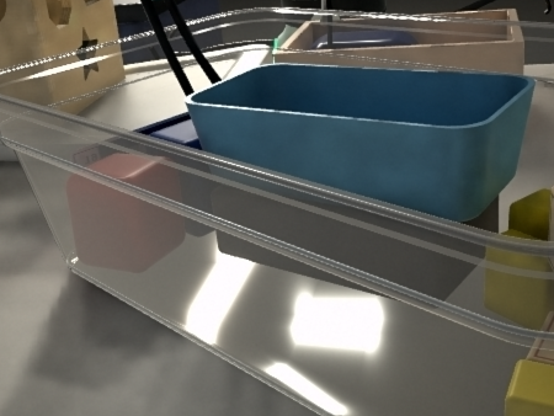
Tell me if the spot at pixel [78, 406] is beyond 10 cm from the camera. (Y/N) Y
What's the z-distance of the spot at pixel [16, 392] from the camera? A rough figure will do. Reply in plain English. Somewhere near 30 cm.
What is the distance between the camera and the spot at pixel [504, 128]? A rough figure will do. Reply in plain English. Approximately 31 cm.
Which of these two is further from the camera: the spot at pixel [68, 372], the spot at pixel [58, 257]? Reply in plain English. The spot at pixel [58, 257], I'd say.
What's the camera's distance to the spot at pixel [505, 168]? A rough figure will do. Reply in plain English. Depth: 33 cm.
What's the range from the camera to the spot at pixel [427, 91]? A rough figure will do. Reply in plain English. 37 cm from the camera.
